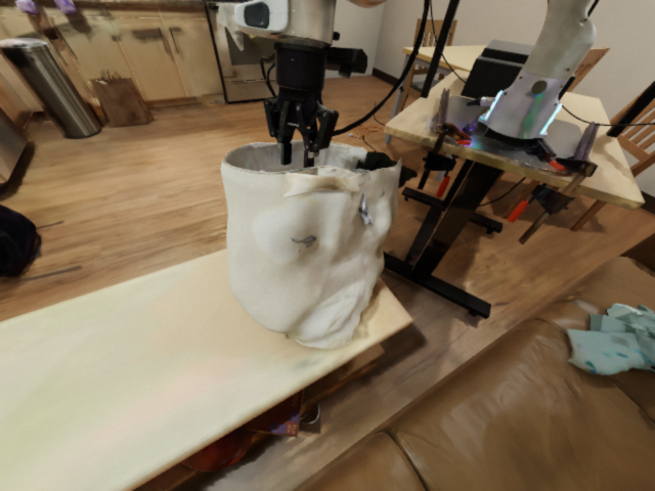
Q: Camera-wise, the teal shirt at (624,344) or the white laundry bag at (285,294), which is closer?
A: the white laundry bag
Q: Quick one: point (531,175) or point (355,219), which is farther out from the camera?
A: point (531,175)
Q: 40 centimetres: is point (613,393) farther than that from the camera? Answer yes or no.
A: yes
Q: Checking: how far is point (311,16) from my camera right now? Roughly is fine.
A: roughly 30 centimetres
Q: Quick one: point (76,270) or point (442,462), which is farther out from the camera?
A: point (76,270)
